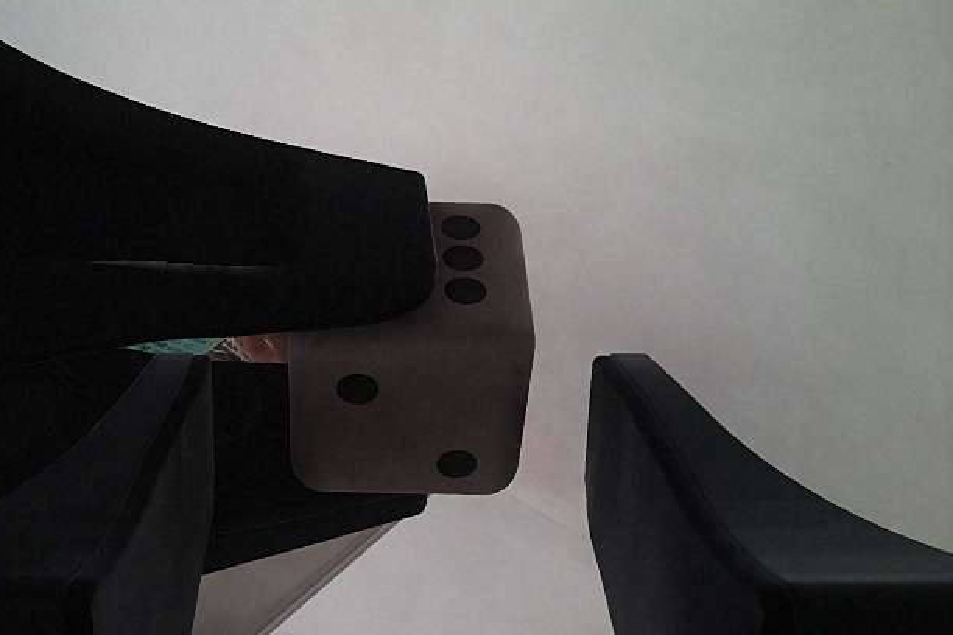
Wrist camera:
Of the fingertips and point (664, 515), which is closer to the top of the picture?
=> the fingertips
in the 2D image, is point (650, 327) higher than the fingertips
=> yes
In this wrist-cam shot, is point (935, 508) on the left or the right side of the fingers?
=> right
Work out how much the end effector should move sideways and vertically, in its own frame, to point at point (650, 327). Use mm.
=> right 73 mm / down 72 mm
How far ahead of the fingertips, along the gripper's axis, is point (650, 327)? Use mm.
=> 164 mm
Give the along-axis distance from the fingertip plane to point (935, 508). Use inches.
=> 4.4 in
